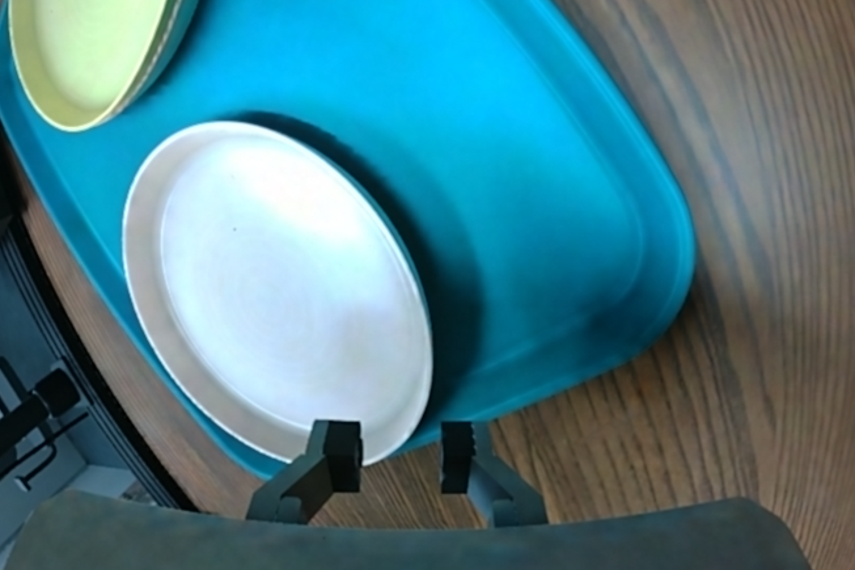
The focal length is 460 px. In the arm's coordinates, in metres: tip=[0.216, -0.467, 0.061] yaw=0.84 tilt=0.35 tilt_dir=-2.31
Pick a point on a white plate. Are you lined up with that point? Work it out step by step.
White plate: pixel (348, 336)
Going straight down, the gripper lands at: (454, 337)
Gap right in the image ~ -0.049 m
Gap up in the image ~ -0.009 m
Image right, in the arm's axes = (cos(yaw), sin(yaw)) = (cos(0.84), sin(0.84)) = (0.667, 0.745)
Image up, in the arm's axes = (-sin(yaw), cos(yaw)) = (-0.745, 0.667)
Move = gap right * image right + gap up * image up = -0.049 * (0.667, 0.745) + (-0.009) * (-0.745, 0.667) = (-0.026, -0.043) m
Goal = tip + move = (0.216, -0.467) + (-0.026, -0.043) = (0.190, -0.510) m
Distance to move = sqrt((-0.026)**2 + (-0.043)**2) = 0.050 m
Lined up (within 0.02 m)? 0.050 >= 0.02, so no
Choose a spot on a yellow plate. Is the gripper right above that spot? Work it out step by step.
Yellow plate: pixel (96, 26)
Going straight down, the gripper lands at: (454, 337)
Gap right in the image ~ -0.195 m
Gap up in the image ~ 0.153 m
Image right, in the arm's axes = (cos(yaw), sin(yaw)) = (cos(0.84), sin(0.84)) = (0.667, 0.745)
Image up, in the arm's axes = (-sin(yaw), cos(yaw)) = (-0.745, 0.667)
Move = gap right * image right + gap up * image up = -0.195 * (0.667, 0.745) + 0.153 * (-0.745, 0.667) = (-0.244, -0.043) m
Goal = tip + move = (0.216, -0.467) + (-0.244, -0.043) = (-0.028, -0.510) m
Distance to move = sqrt((-0.244)**2 + (-0.043)**2) = 0.248 m
Lined up (within 0.02 m)? 0.248 >= 0.02, so no
